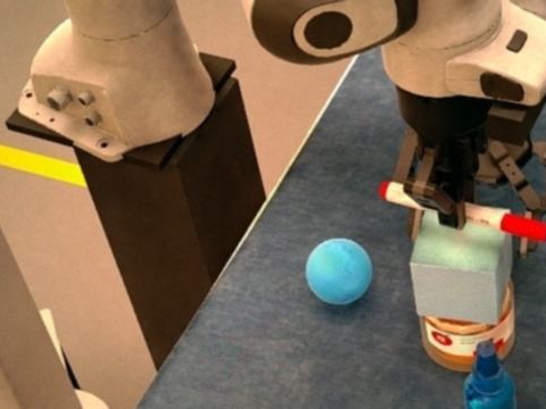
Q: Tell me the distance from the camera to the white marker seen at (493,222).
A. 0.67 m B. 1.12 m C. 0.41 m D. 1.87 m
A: B. 1.12 m
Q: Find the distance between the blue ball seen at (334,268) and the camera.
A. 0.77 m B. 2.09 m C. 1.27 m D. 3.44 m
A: C. 1.27 m
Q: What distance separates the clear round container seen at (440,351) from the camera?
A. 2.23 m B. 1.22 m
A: B. 1.22 m
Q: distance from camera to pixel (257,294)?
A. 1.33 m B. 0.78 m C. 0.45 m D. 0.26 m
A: A. 1.33 m
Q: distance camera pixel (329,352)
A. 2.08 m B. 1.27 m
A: B. 1.27 m
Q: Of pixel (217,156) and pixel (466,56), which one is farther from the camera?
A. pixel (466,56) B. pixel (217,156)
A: B. pixel (217,156)
